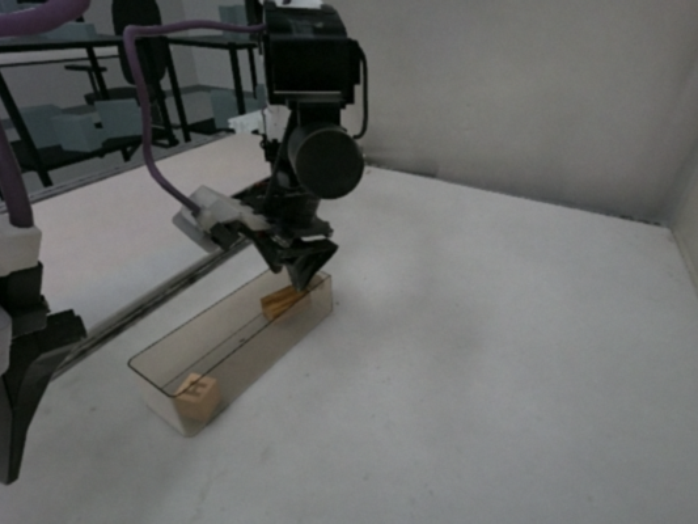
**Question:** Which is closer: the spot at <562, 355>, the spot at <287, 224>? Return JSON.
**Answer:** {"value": "spot at <287, 224>"}

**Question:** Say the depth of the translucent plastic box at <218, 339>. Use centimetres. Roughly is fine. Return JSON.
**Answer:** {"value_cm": 46}

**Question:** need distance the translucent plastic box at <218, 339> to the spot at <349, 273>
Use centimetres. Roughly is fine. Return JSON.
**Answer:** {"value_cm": 22}

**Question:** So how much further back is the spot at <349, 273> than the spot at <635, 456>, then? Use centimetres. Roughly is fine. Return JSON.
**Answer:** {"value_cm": 25}

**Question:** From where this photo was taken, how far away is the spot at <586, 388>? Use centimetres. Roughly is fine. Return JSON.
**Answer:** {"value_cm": 41}

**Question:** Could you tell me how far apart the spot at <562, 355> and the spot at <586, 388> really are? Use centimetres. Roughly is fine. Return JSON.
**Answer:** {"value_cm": 5}

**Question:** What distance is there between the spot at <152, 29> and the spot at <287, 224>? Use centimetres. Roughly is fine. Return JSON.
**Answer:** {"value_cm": 18}

